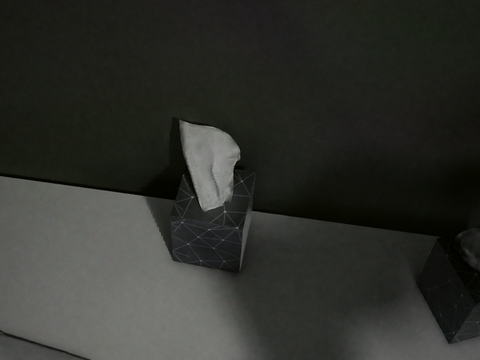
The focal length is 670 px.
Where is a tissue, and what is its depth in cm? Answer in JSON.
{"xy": [217, 154], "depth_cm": 100.5}
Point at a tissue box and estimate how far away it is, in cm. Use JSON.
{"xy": [457, 317], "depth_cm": 93.9}
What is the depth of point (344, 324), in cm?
99.9
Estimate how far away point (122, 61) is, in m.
0.95
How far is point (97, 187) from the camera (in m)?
1.20
